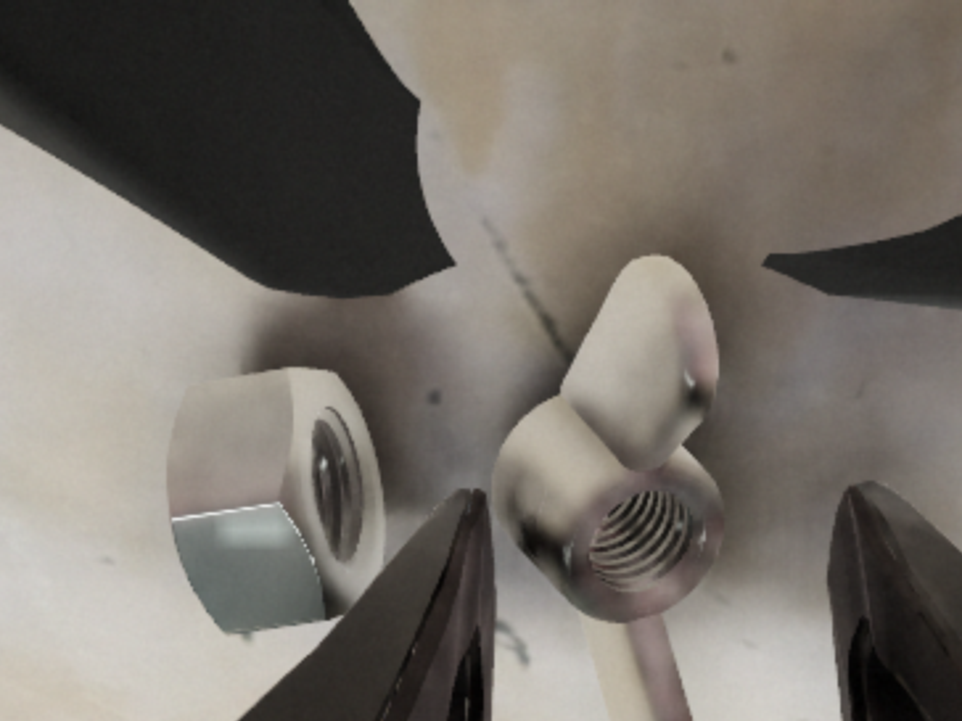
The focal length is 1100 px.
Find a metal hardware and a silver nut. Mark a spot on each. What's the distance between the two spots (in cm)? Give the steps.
Metal hardware: at (630, 410), depth ≈ 9.4 cm
Silver nut: at (286, 505), depth ≈ 9.5 cm
Difference in the image plane ≈ 3.1 cm
Depth difference = 9.5 − 9.4 = 0.1 cm
Distance = √(difference in the image plane² + depth difference²) = √(3.1² + 0.1²) = 3.1 cm
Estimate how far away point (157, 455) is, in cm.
11.9
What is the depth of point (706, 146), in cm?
10.3
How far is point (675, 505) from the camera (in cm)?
10.8
